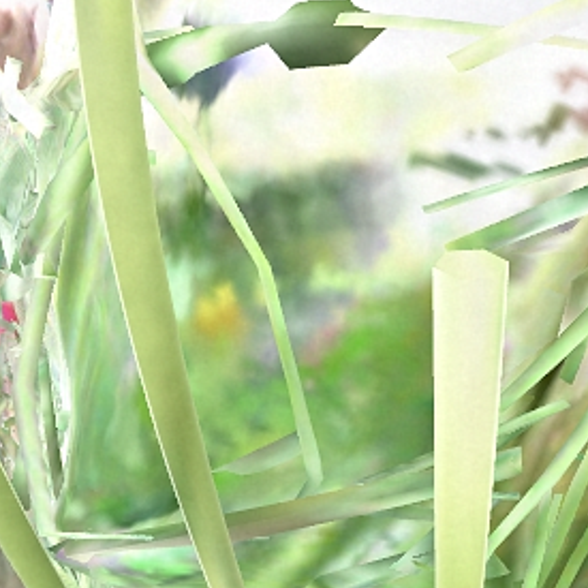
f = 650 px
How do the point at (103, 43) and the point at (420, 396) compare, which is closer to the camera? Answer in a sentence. Of the point at (103, 43) and the point at (420, 396), the shallower in depth is the point at (103, 43).
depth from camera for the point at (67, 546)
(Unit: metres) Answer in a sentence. The depth of the point at (67, 546) is 0.089 m.
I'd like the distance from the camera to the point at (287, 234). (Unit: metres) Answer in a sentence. The point at (287, 234) sits 0.077 m from the camera.
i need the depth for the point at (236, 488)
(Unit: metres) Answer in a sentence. The point at (236, 488) appears at a camera distance of 0.086 m.
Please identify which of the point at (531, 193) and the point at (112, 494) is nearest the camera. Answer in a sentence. For the point at (531, 193) versus the point at (112, 494), closer to the camera is the point at (531, 193).
